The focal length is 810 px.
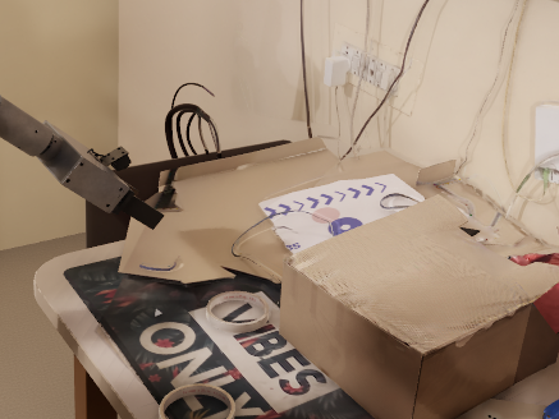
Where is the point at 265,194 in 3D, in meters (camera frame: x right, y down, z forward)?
(-0.023, -0.027, 1.466)

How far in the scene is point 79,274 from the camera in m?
1.219

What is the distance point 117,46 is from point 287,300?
1751 millimetres

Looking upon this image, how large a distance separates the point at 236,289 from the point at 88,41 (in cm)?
158.6

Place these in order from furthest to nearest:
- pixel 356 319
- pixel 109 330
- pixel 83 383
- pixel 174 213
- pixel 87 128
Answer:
1. pixel 87 128
2. pixel 174 213
3. pixel 83 383
4. pixel 109 330
5. pixel 356 319

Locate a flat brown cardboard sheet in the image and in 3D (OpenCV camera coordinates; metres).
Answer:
(198, 205), at (-0.134, -0.009, 1.412)

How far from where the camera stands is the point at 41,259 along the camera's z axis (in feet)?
8.769

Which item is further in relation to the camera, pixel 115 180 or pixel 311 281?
pixel 115 180

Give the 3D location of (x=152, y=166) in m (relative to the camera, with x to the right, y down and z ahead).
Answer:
(-0.235, -0.083, 1.572)

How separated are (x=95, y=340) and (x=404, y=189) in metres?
0.588

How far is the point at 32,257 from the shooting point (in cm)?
268.3

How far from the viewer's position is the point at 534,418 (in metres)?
0.984

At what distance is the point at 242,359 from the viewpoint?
3.482ft

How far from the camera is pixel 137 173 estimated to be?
1.542 meters

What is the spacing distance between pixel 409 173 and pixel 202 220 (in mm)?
399

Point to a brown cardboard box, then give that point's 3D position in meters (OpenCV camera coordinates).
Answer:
(344, 298), at (0.079, 0.106, 0.982)

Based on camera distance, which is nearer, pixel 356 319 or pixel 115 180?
pixel 356 319

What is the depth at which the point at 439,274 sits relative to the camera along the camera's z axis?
1.014 meters

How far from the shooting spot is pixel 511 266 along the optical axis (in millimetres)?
1058
